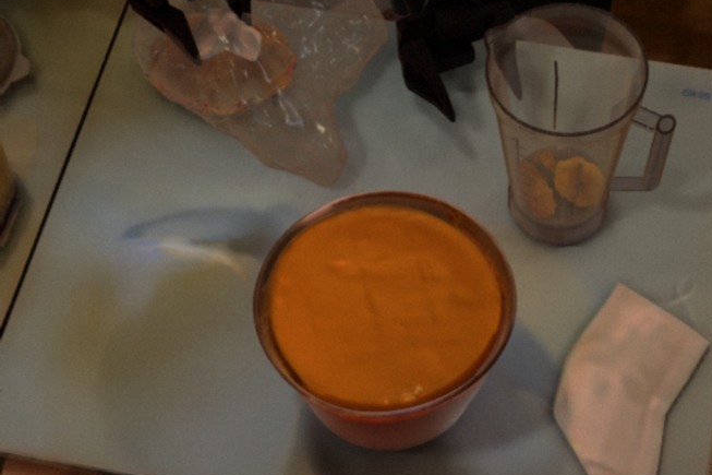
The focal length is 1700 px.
Can you tell whether the clear plastic blender jar at (568, 51) is broader than 0.054 m? (yes/no) -> Yes
